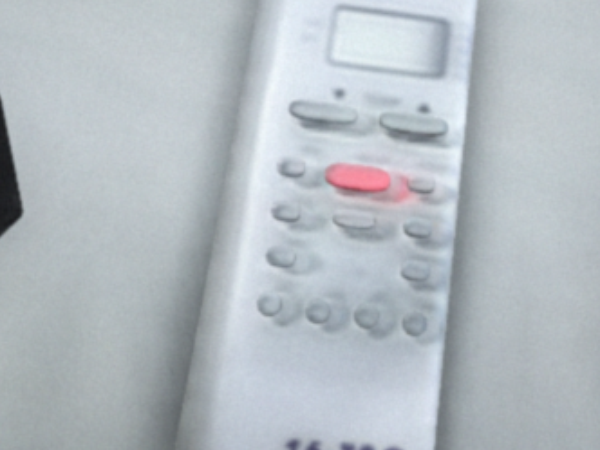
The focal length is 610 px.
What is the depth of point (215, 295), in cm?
12.5
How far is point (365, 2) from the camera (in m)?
0.142
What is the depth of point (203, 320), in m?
0.125
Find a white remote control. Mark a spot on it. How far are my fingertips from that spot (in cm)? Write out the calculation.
Where the fingertips would meet: at (322, 164), depth ≈ 9.4 cm
White remote control: at (313, 163), depth ≈ 13.2 cm
Forward = object depth − fingertip depth = 13.2 − 9.4 = 3.8 cm
Right of the fingertips ≈ -0.3 cm
Down from the fingertips ≈ -0.6 cm
Straight-line distance = √(forward² + right² + down²) = √(3.8² + (-0.3)² + (-0.6)²) = 3.9 cm
